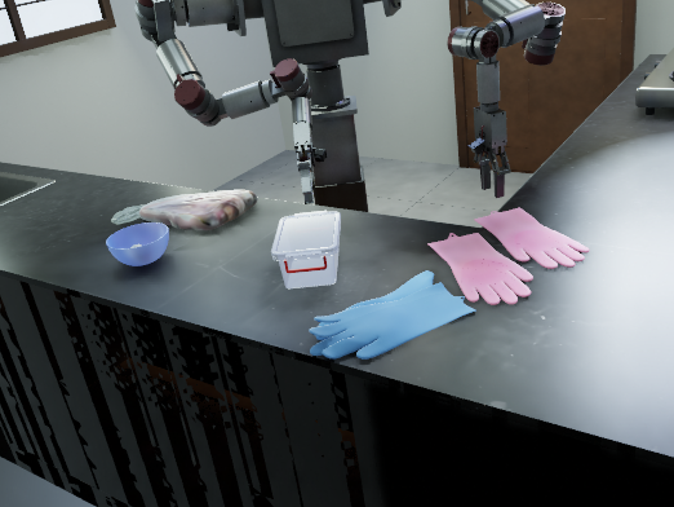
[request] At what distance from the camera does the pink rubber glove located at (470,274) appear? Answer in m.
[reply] 1.49 metres.
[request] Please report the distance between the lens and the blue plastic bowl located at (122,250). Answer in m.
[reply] That's 1.69 metres.
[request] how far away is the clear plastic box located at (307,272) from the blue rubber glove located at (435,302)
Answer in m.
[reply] Somewhere around 0.29 metres.
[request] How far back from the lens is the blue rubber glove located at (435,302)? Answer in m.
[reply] Around 1.41 metres.
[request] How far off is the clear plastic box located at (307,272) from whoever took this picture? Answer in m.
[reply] The clear plastic box located at (307,272) sits about 1.52 metres away.
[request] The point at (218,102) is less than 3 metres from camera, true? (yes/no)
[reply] Yes.
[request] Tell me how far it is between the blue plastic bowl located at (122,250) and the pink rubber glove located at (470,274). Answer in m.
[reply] ~0.82 metres
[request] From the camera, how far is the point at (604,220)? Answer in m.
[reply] It's 1.64 metres away.
